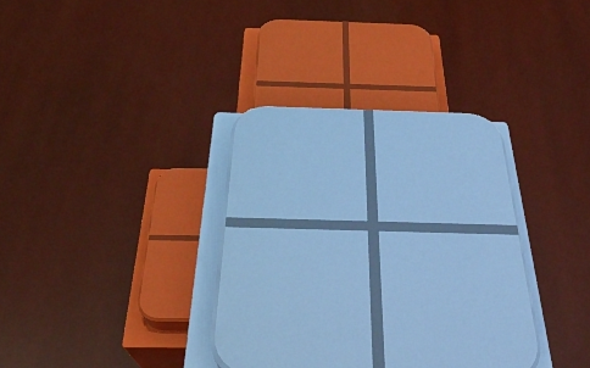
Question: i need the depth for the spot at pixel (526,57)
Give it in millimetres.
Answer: It's about 173 millimetres away.

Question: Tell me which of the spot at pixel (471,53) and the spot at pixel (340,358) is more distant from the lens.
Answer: the spot at pixel (471,53)

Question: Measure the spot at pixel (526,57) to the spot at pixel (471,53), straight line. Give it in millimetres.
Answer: 16 millimetres

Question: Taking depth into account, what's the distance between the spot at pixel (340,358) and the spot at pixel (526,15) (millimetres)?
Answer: It's about 165 millimetres.

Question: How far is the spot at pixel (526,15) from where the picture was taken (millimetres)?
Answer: 182 millimetres or so.

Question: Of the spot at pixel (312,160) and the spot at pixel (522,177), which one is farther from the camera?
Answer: The spot at pixel (522,177) is further away.

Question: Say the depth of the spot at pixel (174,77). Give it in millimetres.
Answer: The depth is 167 millimetres.

